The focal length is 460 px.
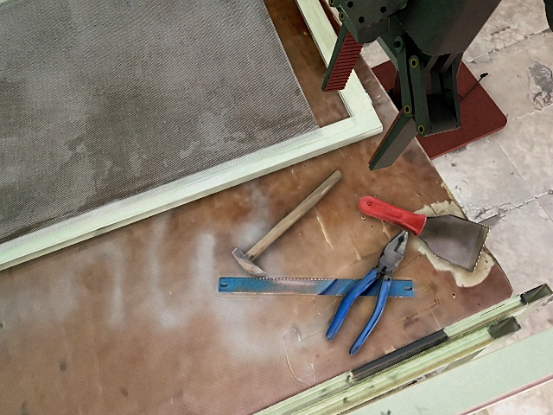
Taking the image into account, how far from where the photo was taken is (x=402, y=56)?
0.329 metres

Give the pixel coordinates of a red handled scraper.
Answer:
(454, 240)

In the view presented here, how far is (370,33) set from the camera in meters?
0.315

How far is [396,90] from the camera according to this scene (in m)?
1.740

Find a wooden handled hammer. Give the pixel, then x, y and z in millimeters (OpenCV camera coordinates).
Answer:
(244, 259), at (-54, 87, 770)

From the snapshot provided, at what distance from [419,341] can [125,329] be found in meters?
0.471

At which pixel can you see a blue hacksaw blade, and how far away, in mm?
(247, 284), 767 mm

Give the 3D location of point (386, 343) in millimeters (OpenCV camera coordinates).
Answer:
(166, 206, 699)

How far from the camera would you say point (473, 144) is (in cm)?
171.1

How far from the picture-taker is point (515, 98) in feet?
5.762

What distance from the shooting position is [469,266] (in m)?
0.715

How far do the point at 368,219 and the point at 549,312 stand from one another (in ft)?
3.308

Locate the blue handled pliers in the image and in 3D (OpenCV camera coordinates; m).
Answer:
(387, 264), at (0.175, 0.091, 0.730)

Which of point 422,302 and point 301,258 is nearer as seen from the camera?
point 422,302

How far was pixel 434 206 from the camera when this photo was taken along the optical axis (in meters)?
0.773

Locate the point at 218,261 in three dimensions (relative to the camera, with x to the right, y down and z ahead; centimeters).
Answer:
(-10.0, 9.3, 79.4)

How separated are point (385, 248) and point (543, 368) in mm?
270

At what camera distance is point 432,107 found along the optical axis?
33.6 cm

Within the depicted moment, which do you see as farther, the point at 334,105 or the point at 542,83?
the point at 542,83

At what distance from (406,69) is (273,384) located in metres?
0.531

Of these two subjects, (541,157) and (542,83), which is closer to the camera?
(541,157)
